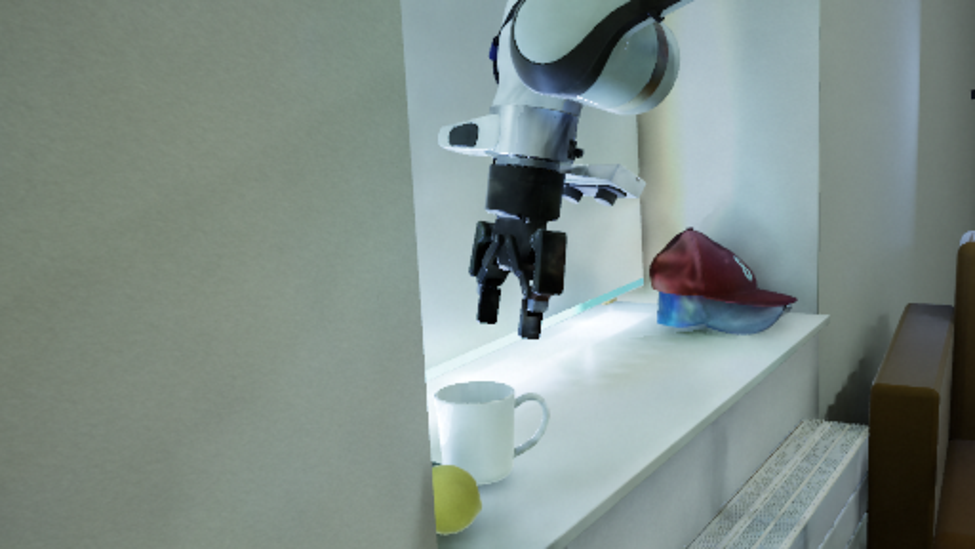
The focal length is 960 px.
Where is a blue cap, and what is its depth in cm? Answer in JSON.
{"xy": [686, 307], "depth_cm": 173.5}
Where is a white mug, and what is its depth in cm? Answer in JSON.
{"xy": [488, 431], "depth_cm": 105.8}
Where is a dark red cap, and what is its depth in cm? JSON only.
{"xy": [720, 271], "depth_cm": 171.2}
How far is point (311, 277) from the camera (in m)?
0.650
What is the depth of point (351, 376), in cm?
68.9
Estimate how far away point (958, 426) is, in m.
2.068
